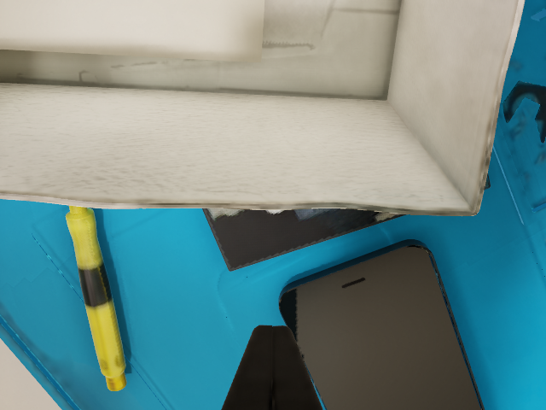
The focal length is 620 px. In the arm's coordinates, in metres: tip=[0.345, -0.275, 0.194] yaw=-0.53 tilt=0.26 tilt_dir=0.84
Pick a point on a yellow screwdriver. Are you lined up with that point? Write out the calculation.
Yellow screwdriver: pixel (90, 246)
Going straight down, the gripper lands at: (255, 145)
Gap right in the picture ≈ -0.063 m
Gap up in the picture ≈ -0.037 m
Picture right, in the arm's axes = (cos(yaw), sin(yaw)) = (cos(-0.53), sin(-0.53)) = (0.863, -0.506)
Picture up, in the arm's axes = (-sin(yaw), cos(yaw)) = (0.506, 0.863)
Move = gap right × picture right + gap up × picture up = -0.063 × (0.863, -0.506) + (-0.037) × (0.506, 0.863) = (-0.073, 0.000) m
Goal = tip + move = (0.345, -0.275) + (-0.073, 0.000) = (0.272, -0.275) m
Distance to move = √((-0.073)² + 0.000²) = 0.073 m
Lined up (within 0.02 m)? 0.073 ≥ 0.02, so no
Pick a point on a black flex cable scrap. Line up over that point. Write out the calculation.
Black flex cable scrap: pixel (533, 89)
Going straight down, the gripper lands at: (255, 145)
Gap right in the picture ≈ 0.104 m
Gap up in the picture ≈ 0.019 m
Picture right, in the arm's axes = (cos(yaw), sin(yaw)) = (cos(-0.53), sin(-0.53)) = (0.863, -0.506)
Picture up, in the arm's axes = (-sin(yaw), cos(yaw)) = (0.506, 0.863)
Move = gap right × picture right + gap up × picture up = 0.104 × (0.863, -0.506) + 0.019 × (0.506, 0.863) = (0.099, -0.036) m
Goal = tip + move = (0.345, -0.275) + (0.099, -0.036) = (0.444, -0.311) m
Distance to move = √(0.099² + (-0.036)²) = 0.105 m
Lined up to begin with (within 0.02 m)? 0.105 ≥ 0.02, so no
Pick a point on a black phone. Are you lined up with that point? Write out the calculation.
Black phone: pixel (438, 273)
Going straight down, the gripper lands at: (255, 145)
Gap right in the picture ≈ 0.074 m
Gap up in the picture ≈ -0.055 m
Picture right, in the arm's axes = (cos(yaw), sin(yaw)) = (cos(-0.53), sin(-0.53)) = (0.863, -0.506)
Picture up, in the arm's axes = (-sin(yaw), cos(yaw)) = (0.506, 0.863)
Move = gap right × picture right + gap up × picture up = 0.074 × (0.863, -0.506) + (-0.055) × (0.506, 0.863) = (0.036, -0.085) m
Goal = tip + move = (0.345, -0.275) + (0.036, -0.085) = (0.381, -0.360) m
Distance to move = √(0.036² + (-0.085)²) = 0.092 m
Lined up (within 0.02 m)? 0.092 ≥ 0.02, so no
